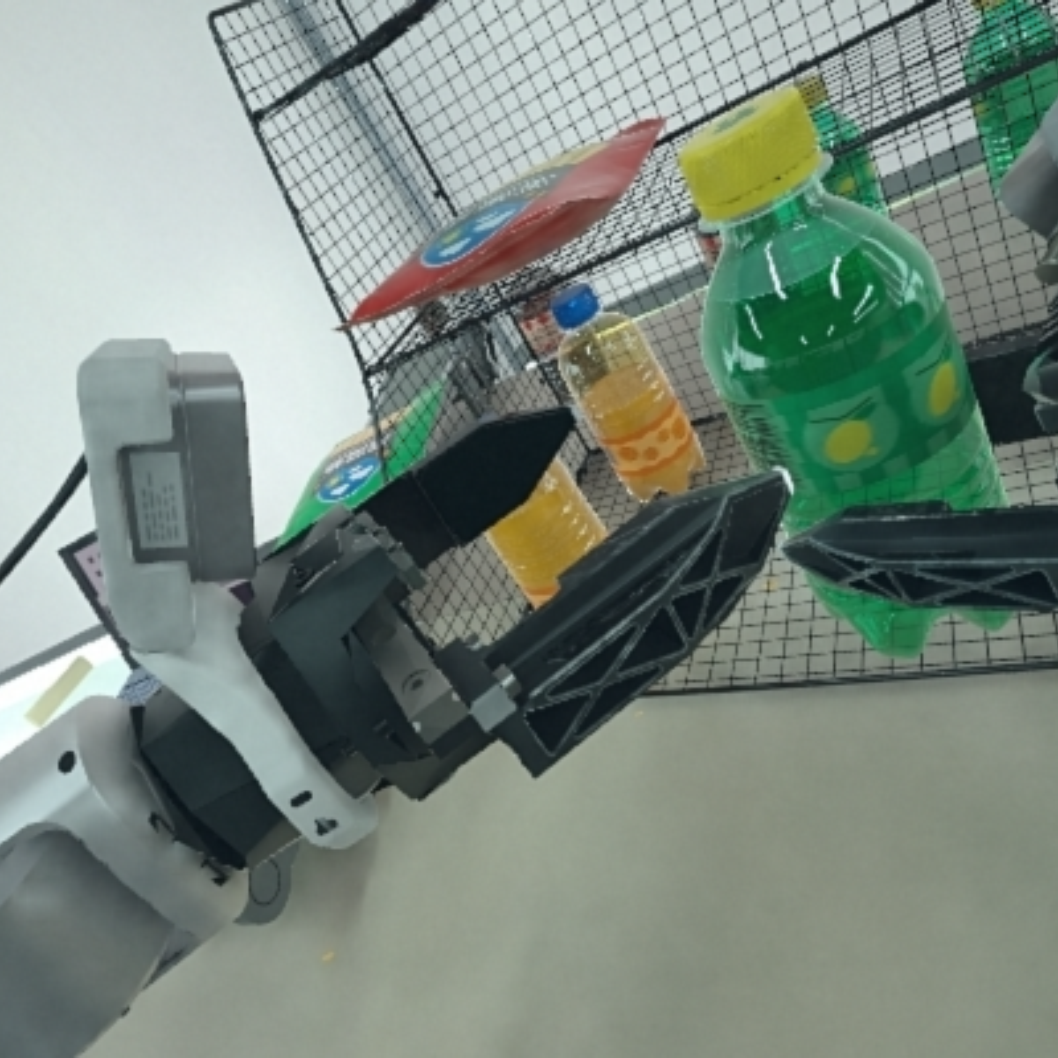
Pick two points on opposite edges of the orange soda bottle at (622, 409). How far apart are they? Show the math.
Real size ≈ 5.9 cm
Edges: (590, 427), (668, 384)
Size in the image = √((668 - 590)² + (427 - 384)²) = 89 px
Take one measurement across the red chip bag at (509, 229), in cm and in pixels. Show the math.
Real size ≈ 21.2 cm
Edges: (338, 332), (655, 142)
Size in the image = √((655 - 338)² + (332 - 142)²) = 370 px
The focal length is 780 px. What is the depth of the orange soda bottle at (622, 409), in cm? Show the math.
Distance from the camera = focal length · real size / size in the image = 780 · 5.9 / 89 = 51.7 cm
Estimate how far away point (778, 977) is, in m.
0.30
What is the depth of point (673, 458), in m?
0.54
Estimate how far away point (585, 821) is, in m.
0.40
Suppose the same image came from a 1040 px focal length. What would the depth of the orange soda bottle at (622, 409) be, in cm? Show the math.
Distance from the camera = focal length · real size / size in the image = 1040 · 5.9 / 89 = 68.9 cm
